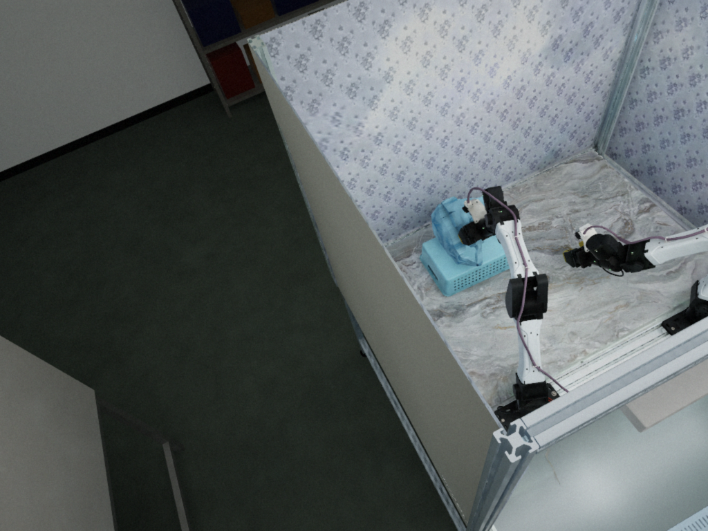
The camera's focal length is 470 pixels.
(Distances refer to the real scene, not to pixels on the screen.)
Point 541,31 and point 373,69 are 0.56 m apart.
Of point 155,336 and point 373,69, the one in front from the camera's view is point 373,69.
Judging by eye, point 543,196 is 1.85 m from the camera.
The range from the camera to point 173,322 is 2.75 m.
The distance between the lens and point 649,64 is 1.61 m.
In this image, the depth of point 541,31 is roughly 1.43 m.
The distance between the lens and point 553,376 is 1.45 m.
